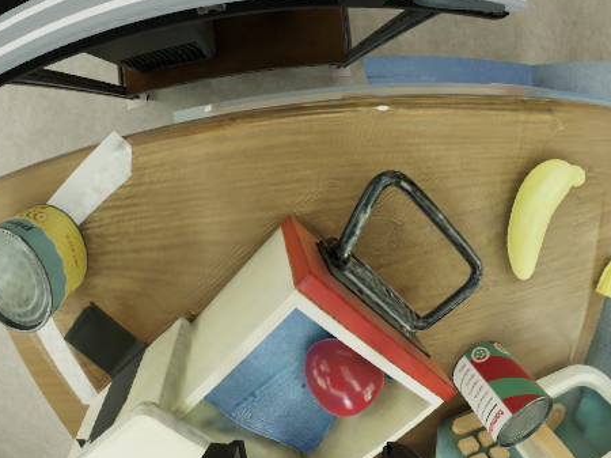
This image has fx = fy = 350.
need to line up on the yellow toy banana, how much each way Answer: The offset is 0.154 m to the right and 0.093 m up.
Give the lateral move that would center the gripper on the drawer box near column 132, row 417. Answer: Roughly 0.078 m to the left.
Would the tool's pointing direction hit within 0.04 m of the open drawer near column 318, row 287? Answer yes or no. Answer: No
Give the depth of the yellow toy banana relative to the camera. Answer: Depth: 0.209 m.
